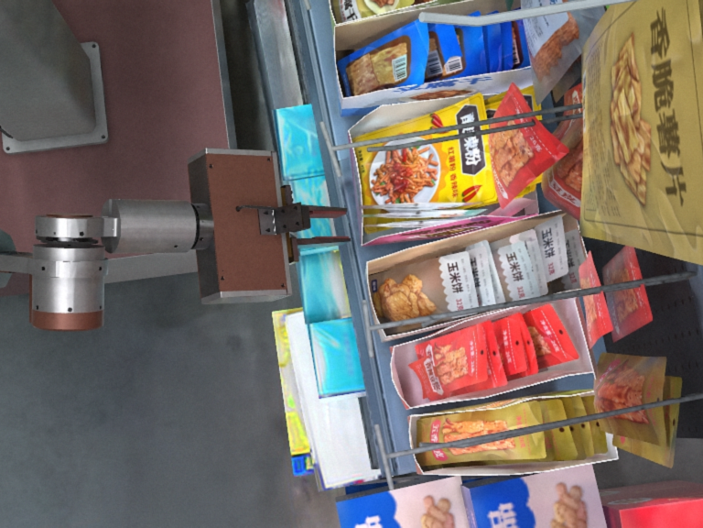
Along the optical axis, the white snack packet at pixel 517,259 is offset behind the hanging tan bag at pixel 622,193 by 0.54 meters.
From where the picture was taken, the point at 297,454 is about 1.79 meters away.
Measured from the camera, the farther of the point at 362,375 and the point at 657,432 is the point at 362,375.
